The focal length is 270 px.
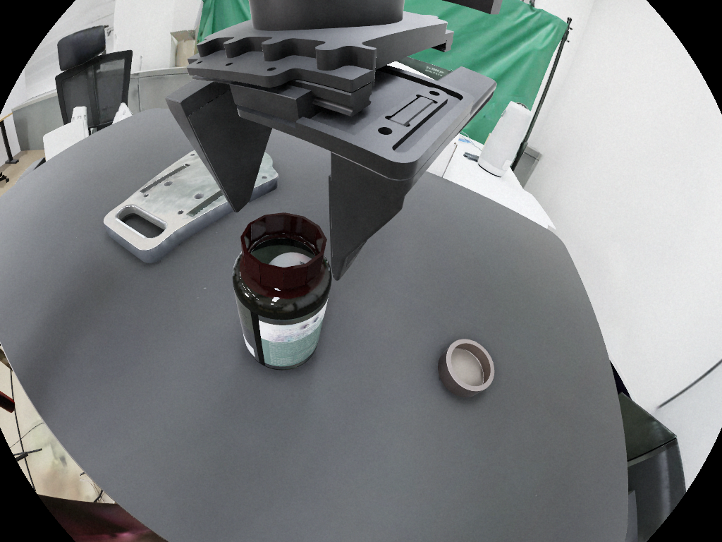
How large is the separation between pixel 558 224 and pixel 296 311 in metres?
1.741

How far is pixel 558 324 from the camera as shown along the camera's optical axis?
32.5 cm

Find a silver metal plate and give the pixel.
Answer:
[185,197]

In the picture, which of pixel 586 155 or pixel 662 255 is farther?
pixel 586 155

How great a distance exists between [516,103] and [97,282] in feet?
3.467

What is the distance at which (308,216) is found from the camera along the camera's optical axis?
1.152 feet

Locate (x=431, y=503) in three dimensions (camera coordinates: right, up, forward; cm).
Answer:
(5.4, -17.8, 14.9)

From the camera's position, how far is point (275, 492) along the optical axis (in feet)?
0.447

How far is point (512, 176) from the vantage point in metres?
0.899

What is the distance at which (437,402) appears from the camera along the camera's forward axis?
0.703 ft

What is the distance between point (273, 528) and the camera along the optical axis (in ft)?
0.383

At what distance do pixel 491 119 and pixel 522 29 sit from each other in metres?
0.526

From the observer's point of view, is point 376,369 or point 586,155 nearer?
point 376,369

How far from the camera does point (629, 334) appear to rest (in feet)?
2.372

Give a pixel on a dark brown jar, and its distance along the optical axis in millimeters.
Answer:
(282, 280), 134 millimeters

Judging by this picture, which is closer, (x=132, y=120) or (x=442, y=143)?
(x=442, y=143)

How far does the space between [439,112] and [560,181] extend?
72.89 inches

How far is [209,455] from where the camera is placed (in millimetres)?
141

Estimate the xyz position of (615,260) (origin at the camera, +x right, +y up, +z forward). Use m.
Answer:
(1.196, 0.051, 0.872)
